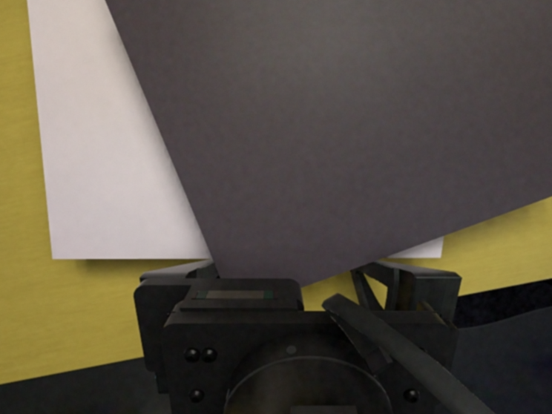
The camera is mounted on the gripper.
<question>depth of pixel (538, 64)
(in centimetres) A rough figure will do.</question>
<answer>14 centimetres</answer>
<question>Camera-to-pixel (185, 410) range? (in centimetres) A rough figure will do.</question>
<answer>10 centimetres</answer>
<question>Of the two, pixel (267, 371) and pixel (240, 56), which is closest to the camera?</question>
<answer>Pixel (267, 371)</answer>
<question>I want the one farther from the camera, pixel (300, 400) or pixel (119, 81).</question>
<answer>Pixel (119, 81)</answer>
<question>How far does the camera sit from pixel (320, 403)? (in centimetres) A rough figure will do.</question>
<answer>7 centimetres</answer>
